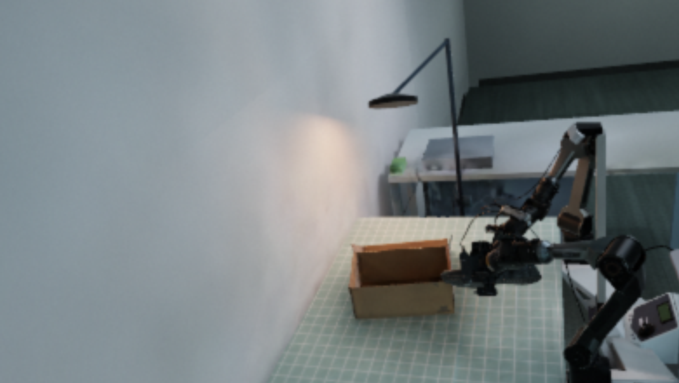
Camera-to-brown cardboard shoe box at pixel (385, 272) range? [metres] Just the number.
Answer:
2.00
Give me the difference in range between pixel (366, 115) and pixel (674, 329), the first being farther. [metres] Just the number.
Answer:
1.14
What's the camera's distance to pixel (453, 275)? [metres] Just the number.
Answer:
1.65
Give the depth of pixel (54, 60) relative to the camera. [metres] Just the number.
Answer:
0.95
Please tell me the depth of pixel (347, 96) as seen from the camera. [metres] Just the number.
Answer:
2.43
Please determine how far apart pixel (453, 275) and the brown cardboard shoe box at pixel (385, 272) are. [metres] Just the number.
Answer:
0.39
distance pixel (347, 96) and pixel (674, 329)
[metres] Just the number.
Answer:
1.44
